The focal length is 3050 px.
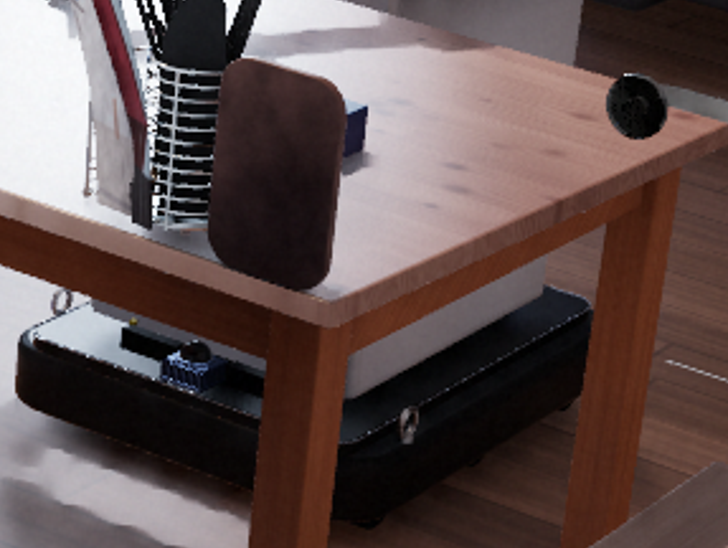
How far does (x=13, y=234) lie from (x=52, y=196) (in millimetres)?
89

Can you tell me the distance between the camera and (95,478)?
3.861 m

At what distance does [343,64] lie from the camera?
3.114 meters

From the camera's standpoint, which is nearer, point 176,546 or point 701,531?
point 701,531

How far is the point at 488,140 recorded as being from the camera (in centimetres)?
293.8

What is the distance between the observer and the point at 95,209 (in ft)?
8.712

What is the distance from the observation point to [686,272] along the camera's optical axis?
4.762m

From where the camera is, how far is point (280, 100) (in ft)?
8.150

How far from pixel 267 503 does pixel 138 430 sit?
121.8cm

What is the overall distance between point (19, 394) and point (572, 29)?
862mm

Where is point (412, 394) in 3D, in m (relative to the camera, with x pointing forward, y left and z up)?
(3.856, -0.061, -0.152)

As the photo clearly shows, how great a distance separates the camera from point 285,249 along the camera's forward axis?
8.271 ft

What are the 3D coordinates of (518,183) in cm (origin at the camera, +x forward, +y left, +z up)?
(283.2, -14.3, 8.3)

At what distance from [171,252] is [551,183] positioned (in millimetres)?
428

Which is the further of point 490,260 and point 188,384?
point 188,384

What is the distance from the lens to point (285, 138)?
8.174 feet

